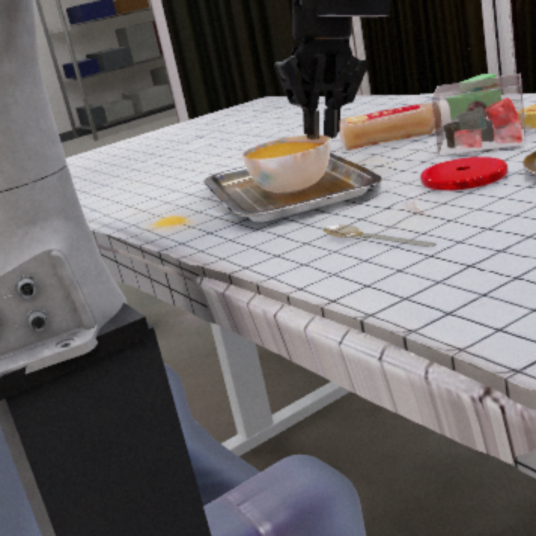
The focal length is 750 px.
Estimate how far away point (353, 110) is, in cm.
142.0
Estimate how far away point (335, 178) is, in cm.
100.2
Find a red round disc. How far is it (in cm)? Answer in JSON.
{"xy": [455, 179], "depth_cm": 84.7}
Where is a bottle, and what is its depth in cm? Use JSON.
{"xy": [374, 128], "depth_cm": 111.1}
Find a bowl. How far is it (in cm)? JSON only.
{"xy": [310, 166], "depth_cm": 93.8}
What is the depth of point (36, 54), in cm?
61.1
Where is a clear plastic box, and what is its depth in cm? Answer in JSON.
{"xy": [464, 133], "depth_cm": 97.8}
